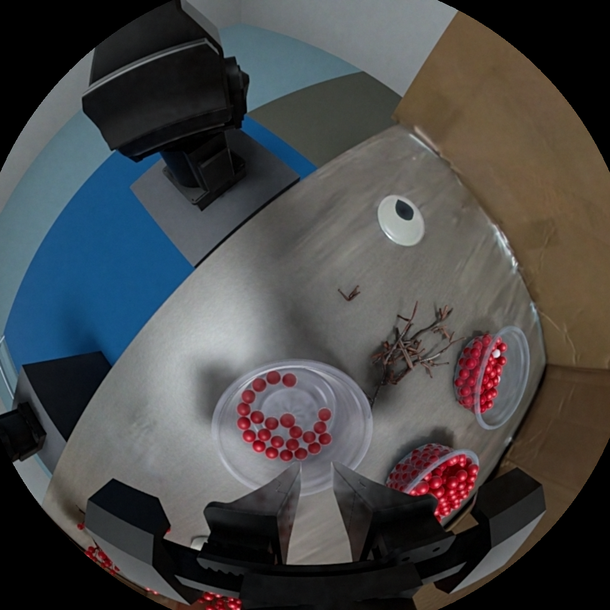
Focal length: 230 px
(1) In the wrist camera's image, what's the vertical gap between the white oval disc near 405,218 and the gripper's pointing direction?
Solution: up by 20.0 cm
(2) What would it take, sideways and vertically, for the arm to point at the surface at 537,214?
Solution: right by 30.7 cm and up by 22.9 cm
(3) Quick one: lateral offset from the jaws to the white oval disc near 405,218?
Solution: right by 10.1 cm
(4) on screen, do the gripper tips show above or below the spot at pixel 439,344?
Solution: below
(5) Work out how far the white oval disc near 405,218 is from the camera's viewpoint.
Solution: around 21.8 cm
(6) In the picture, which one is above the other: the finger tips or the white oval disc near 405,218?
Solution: the white oval disc near 405,218
